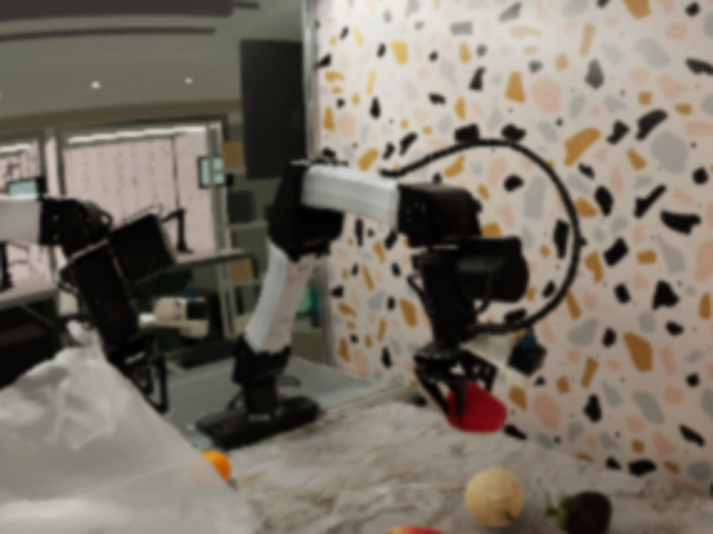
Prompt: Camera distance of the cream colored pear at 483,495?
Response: Around 70.1 cm

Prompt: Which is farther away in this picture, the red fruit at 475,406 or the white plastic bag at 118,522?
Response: The red fruit

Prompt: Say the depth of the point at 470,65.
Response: Around 107.2 cm

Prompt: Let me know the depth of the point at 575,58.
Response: Around 90.4 cm

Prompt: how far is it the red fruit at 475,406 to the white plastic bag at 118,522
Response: Around 42.9 cm

